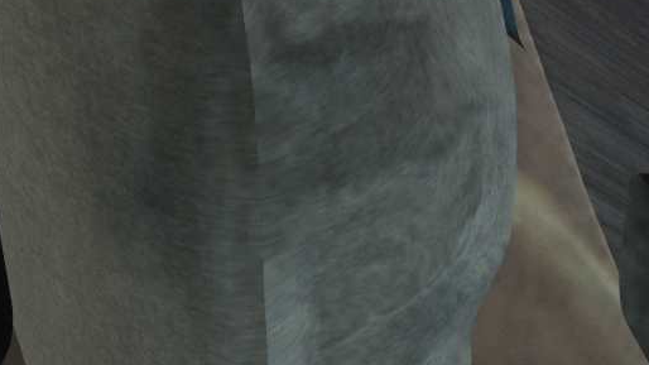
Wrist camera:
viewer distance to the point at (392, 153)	0.14 m
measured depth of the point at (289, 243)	0.14 m
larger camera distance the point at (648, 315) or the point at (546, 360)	The point at (546, 360)
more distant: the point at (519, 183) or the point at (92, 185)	The point at (519, 183)
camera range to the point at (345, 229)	0.15 m
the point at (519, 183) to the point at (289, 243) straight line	0.82 m
